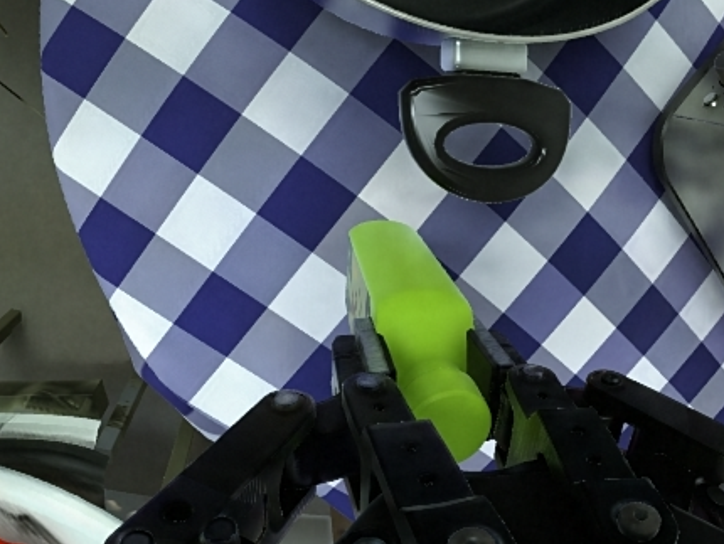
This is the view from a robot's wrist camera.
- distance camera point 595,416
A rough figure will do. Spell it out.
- Ten centimetres
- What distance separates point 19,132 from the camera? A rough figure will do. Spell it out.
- One hundred centimetres
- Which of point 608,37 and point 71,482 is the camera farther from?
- Point 71,482
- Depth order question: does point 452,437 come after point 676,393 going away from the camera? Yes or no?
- No
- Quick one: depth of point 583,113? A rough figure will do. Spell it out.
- Thirty-three centimetres
